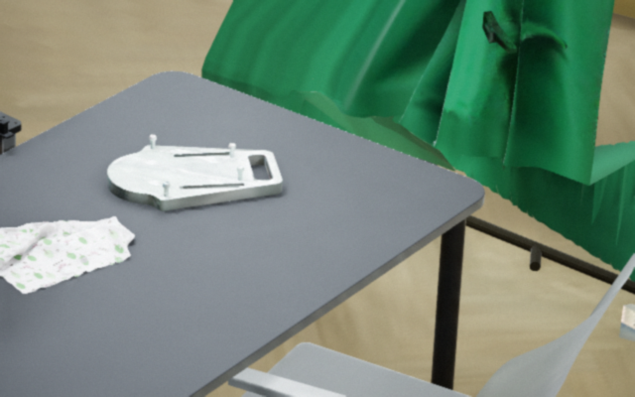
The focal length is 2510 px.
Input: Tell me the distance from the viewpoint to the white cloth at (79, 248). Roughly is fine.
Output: Roughly 13 feet.
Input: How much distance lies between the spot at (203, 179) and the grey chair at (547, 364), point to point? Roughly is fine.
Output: Roughly 2 feet.
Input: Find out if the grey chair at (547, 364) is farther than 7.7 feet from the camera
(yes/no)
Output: Yes.
